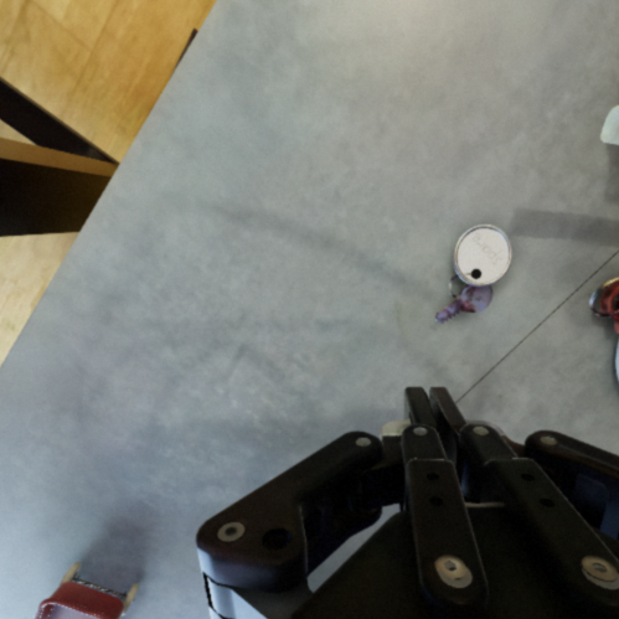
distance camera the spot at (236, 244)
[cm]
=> 22.3
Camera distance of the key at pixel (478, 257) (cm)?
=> 20.9
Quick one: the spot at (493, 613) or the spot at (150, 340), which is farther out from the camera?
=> spot at (150, 340)
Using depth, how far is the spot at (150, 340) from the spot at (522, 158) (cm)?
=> 22.0
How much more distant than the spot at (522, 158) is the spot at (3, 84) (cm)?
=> 63.8
